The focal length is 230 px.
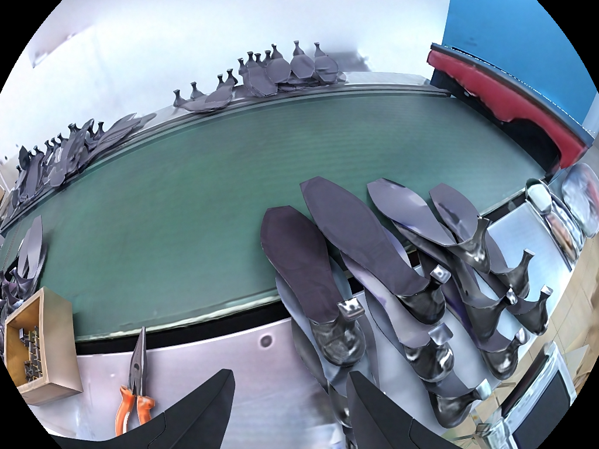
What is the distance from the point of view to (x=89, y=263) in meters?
0.280

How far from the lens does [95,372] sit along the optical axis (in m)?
0.160

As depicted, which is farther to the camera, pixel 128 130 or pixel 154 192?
pixel 128 130

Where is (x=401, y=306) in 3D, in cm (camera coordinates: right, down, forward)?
(11.0, 8.8, 21.6)

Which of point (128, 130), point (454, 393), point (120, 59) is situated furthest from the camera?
point (120, 59)

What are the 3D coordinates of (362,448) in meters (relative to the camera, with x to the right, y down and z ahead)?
(0.021, 0.074, 0.046)

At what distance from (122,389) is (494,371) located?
1.352ft

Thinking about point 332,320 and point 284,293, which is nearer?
point 332,320

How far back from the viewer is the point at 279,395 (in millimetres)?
173

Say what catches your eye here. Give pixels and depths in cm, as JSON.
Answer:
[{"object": "heeled shoe sole", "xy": [484, 307], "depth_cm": 17.5}]

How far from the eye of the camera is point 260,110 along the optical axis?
0.551 metres

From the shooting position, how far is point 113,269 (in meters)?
0.275

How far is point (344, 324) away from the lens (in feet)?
0.533

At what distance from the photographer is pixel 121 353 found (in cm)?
18.4

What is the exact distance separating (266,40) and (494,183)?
1496 millimetres

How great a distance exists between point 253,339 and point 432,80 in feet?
3.482

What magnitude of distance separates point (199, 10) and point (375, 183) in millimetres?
1484

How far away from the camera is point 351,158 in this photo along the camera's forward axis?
1.335 ft
